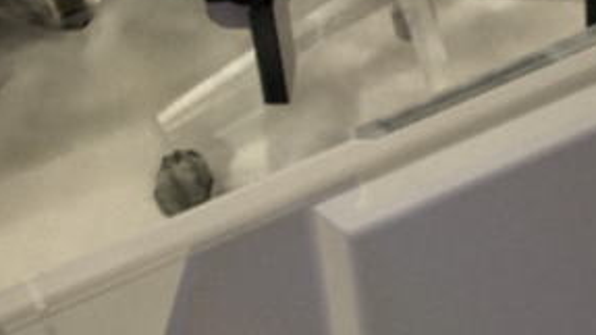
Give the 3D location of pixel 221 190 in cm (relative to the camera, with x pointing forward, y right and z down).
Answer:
(199.6, -8.3, 2.5)

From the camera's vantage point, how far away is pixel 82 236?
198.4 cm

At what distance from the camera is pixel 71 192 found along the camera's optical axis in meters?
2.048

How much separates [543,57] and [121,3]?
1.953 meters

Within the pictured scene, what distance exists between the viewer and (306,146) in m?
2.026

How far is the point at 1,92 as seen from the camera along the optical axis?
2234 millimetres

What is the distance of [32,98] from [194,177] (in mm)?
359

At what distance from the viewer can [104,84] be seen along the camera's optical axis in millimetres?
2202

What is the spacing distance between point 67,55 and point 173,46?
0.137m

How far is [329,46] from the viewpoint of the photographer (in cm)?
216.8

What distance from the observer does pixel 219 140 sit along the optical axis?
2068mm

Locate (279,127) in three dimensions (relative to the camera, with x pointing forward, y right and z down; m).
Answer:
(2.063, -0.021, -0.044)

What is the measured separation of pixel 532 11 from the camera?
213.9 cm

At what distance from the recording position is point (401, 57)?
83.51 inches

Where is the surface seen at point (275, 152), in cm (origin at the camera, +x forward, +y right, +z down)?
(202.8, -2.5, -1.6)

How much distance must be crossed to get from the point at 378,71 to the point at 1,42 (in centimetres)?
51.7
